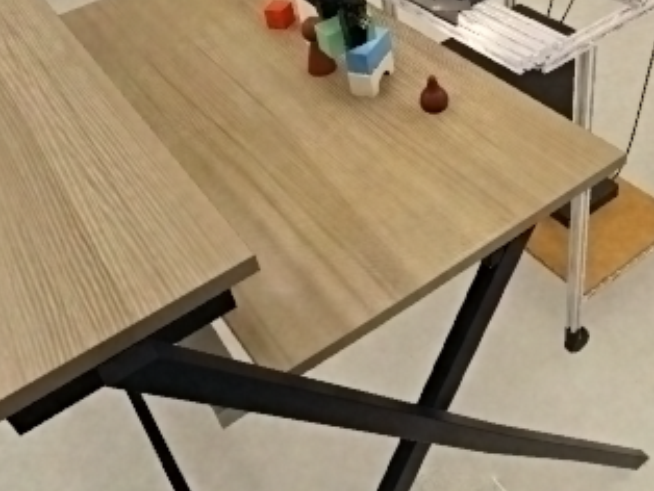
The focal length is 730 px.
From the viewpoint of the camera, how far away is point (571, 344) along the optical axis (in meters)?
1.346

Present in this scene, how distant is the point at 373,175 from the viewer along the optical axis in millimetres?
735

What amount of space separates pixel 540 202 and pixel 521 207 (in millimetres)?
18

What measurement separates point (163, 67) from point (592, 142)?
560 mm

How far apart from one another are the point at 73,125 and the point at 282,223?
0.676 ft

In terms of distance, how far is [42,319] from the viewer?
494 millimetres

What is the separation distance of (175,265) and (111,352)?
67mm

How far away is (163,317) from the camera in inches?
19.17

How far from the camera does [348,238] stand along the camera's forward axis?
0.681 meters

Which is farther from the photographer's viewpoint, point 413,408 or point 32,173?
point 413,408

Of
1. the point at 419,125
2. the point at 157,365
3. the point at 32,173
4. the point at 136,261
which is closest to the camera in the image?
the point at 157,365

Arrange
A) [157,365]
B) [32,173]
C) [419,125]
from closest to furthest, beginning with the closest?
[157,365], [32,173], [419,125]

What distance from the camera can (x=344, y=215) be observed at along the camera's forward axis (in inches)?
27.68

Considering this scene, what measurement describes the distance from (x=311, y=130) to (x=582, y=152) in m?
0.294

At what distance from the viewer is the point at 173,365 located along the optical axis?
48.6 cm

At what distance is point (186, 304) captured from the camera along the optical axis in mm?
491

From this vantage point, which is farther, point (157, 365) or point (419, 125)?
point (419, 125)

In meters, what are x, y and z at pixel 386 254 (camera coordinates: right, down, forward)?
(0.053, 0.008, 0.658)

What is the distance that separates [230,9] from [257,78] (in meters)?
0.206

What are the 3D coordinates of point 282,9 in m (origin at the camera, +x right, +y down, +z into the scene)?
(-0.062, -0.317, 0.957)

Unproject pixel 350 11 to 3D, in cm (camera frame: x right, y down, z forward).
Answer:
(2.3, -23.3, 70.6)

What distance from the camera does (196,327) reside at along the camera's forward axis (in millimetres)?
508

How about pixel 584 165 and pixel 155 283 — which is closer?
pixel 155 283
